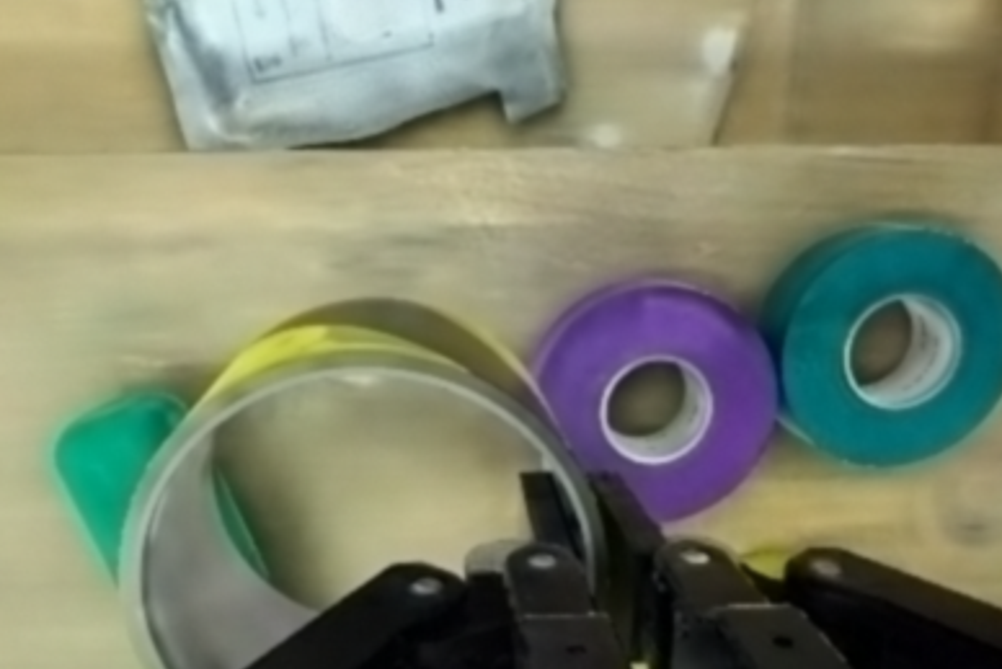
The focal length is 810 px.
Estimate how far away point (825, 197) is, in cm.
24.7
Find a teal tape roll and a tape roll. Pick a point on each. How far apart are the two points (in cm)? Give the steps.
Teal tape roll: at (969, 373), depth ≈ 24.1 cm
Tape roll: at (169, 535), depth ≈ 15.6 cm
Difference in the image plane ≈ 21.0 cm
Depth difference = 24.1 − 15.6 = 8.5 cm
Total distance = √(difference in the image plane² + depth difference²) = √(21.0² + 8.5²) = 22.7 cm
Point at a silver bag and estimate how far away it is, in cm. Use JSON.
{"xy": [380, 6], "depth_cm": 35.2}
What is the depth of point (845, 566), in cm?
12.0
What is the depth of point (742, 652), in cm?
9.3
